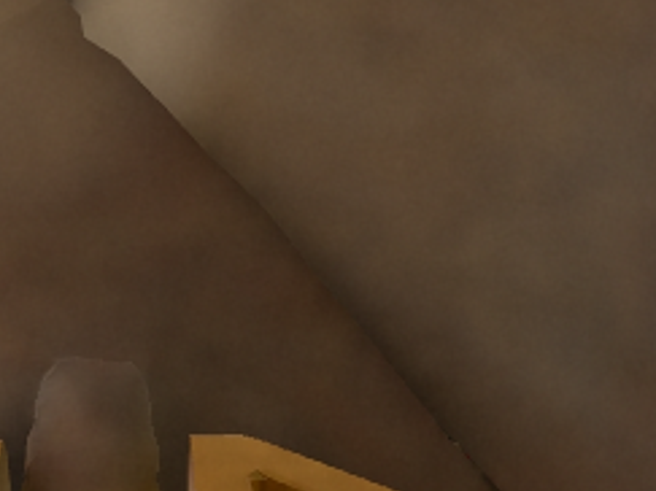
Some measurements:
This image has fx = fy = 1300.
### Tell me the distance between the camera and the spot at pixel [498, 395]. Use a full sentence.
The spot at pixel [498, 395] appears at a camera distance of 5.1 inches.

### How far is the spot at pixel [63, 147] from me, looking through this camera? Tell me briefly.
The depth of the spot at pixel [63, 147] is 5.0 inches.

### Determine the distance from the spot at pixel [282, 122] to the spot at pixel [498, 395]. Use a full sentence.
The vector from the spot at pixel [282, 122] to the spot at pixel [498, 395] has a length of 1.4 inches.

### Can you tell if the spot at pixel [217, 478] is closer to the camera than the spot at pixel [508, 225]?
yes

